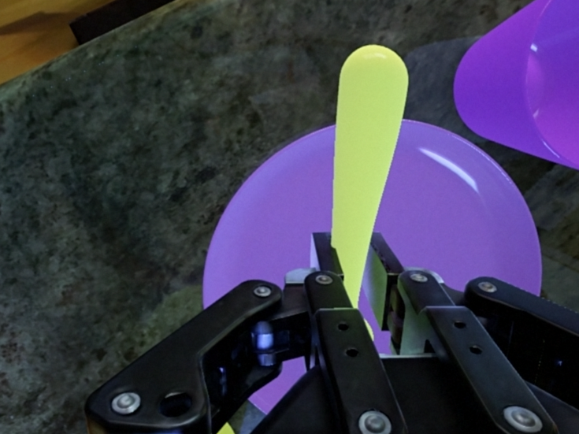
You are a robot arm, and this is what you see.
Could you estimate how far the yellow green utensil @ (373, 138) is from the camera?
Approximately 13.7 centimetres.
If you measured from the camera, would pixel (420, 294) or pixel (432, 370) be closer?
Pixel (432, 370).
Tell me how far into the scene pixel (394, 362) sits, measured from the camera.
Approximately 9.7 centimetres.
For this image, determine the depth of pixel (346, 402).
Approximately 7.7 centimetres.
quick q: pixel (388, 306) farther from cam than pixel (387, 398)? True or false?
True.
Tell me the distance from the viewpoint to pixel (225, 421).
Approximately 11.0 centimetres.
